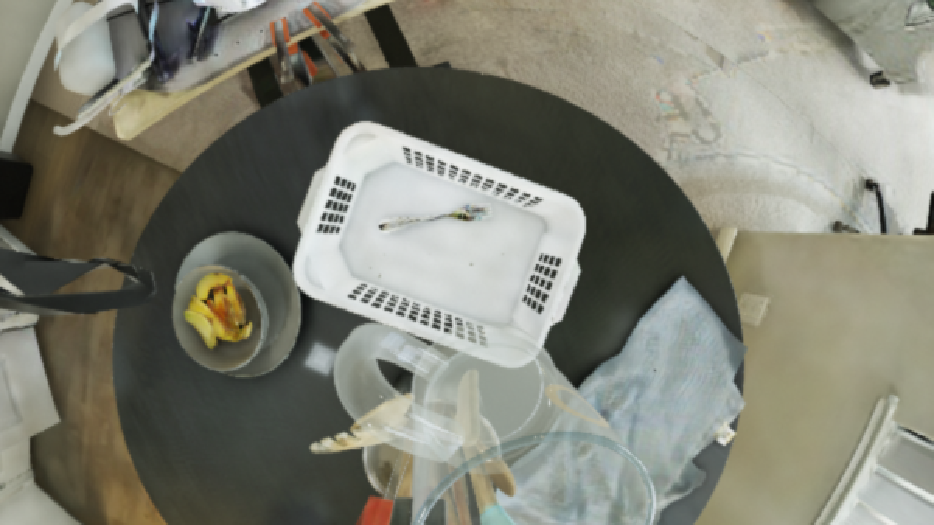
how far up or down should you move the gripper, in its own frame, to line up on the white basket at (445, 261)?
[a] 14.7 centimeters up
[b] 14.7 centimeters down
a
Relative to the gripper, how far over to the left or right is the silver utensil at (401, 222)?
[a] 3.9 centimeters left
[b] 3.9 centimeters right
a
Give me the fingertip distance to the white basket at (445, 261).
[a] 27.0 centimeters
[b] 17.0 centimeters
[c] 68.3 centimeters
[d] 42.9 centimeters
d
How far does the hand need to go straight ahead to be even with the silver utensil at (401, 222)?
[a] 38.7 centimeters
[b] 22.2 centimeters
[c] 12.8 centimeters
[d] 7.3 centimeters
a
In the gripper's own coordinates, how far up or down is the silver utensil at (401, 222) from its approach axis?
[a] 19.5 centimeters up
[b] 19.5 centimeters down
a
